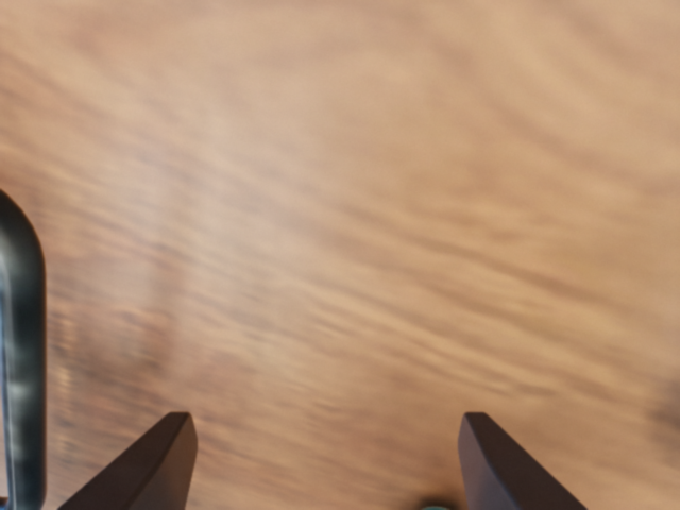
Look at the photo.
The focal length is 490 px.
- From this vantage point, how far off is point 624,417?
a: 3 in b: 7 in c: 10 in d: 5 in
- d: 5 in
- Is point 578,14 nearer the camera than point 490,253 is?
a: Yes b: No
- a: Yes
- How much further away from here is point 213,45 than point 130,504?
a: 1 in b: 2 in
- a: 1 in
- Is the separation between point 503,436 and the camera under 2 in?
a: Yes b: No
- b: No
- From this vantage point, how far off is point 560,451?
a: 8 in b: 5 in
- b: 5 in
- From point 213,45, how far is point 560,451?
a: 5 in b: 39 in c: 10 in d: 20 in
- a: 5 in
